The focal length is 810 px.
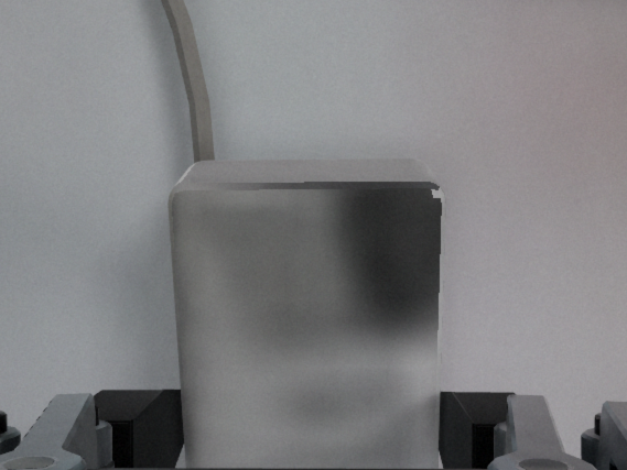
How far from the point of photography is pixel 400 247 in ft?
0.52

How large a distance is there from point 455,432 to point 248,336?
4.6cm

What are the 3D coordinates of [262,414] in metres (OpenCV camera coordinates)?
(-0.011, 0.038, 0.170)

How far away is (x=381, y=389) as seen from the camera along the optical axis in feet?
0.55

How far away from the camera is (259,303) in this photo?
0.536 feet

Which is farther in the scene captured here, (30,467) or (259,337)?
(259,337)

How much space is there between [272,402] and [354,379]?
0.70 inches

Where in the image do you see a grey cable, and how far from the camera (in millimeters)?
(187, 44), 179 millimeters

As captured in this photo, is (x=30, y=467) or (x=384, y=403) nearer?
(x=30, y=467)

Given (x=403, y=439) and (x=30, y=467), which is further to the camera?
(x=403, y=439)

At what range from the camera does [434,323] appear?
0.541 ft

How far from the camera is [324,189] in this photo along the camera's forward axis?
0.16 m

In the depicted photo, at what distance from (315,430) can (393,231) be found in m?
0.05

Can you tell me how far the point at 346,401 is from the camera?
16.9 cm

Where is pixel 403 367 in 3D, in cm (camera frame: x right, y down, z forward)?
(1.9, 2.7, 16.7)

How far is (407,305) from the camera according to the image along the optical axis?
0.534 ft

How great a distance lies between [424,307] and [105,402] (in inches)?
2.53

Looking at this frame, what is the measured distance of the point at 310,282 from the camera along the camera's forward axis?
0.16 m
